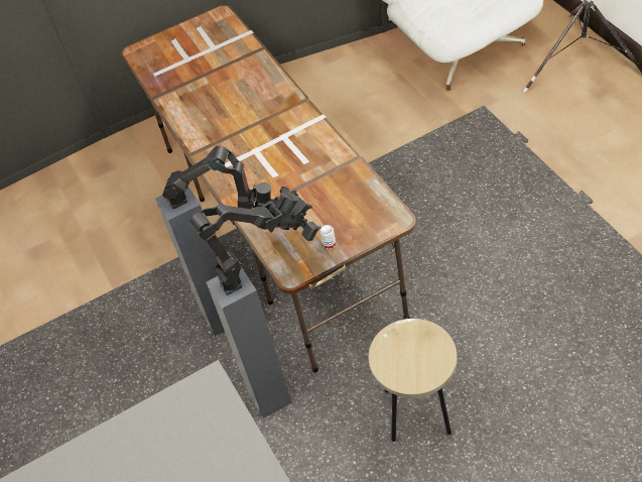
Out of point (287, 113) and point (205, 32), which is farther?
point (205, 32)

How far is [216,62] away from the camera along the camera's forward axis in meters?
4.300

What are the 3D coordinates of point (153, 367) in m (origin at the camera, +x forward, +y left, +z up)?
(4.091, 0.761, -0.575)

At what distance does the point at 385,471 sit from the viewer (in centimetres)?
364.0

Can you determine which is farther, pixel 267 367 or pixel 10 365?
pixel 10 365

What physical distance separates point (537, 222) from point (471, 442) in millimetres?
1202

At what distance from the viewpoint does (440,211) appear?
4453mm

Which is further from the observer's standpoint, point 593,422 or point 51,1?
point 51,1

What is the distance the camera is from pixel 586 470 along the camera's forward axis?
353.9 cm

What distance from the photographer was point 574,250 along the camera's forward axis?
4.203m

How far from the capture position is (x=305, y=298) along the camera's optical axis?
4.224 meters

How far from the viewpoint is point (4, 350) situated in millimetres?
4257

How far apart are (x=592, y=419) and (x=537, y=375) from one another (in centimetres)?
28.7

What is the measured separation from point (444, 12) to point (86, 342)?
2.466 metres

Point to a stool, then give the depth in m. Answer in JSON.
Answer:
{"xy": [419, 368], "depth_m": 3.399}

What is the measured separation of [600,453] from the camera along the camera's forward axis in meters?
3.576

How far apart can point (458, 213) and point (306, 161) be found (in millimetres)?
981

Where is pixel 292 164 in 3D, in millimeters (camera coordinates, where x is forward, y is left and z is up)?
(3809, 119, 322)
